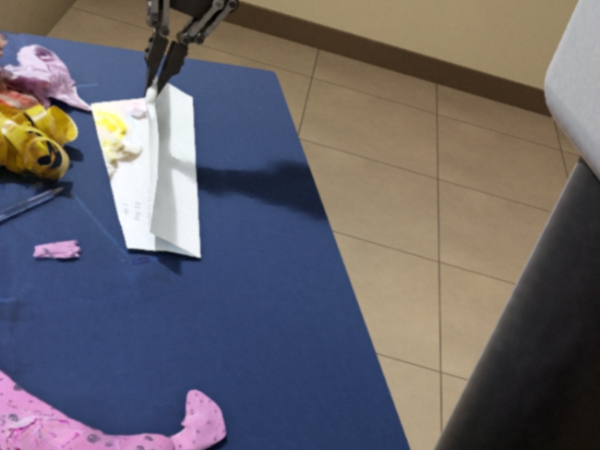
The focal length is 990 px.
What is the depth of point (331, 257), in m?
0.925
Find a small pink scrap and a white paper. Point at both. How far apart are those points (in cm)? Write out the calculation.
Small pink scrap: at (41, 250), depth: about 82.6 cm
White paper: at (149, 191), depth: about 93.4 cm
Offset in the image plane: about 9.4 cm
Depth offset = 93.4 - 82.6 = 10.8 cm
Distance = sqrt(offset in the image plane^2 + depth offset^2) = sqrt(9.4^2 + 10.8^2) = 14.3 cm
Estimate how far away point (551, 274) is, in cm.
68.4
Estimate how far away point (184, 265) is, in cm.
86.0
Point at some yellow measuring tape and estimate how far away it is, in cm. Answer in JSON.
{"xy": [21, 154], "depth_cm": 88.9}
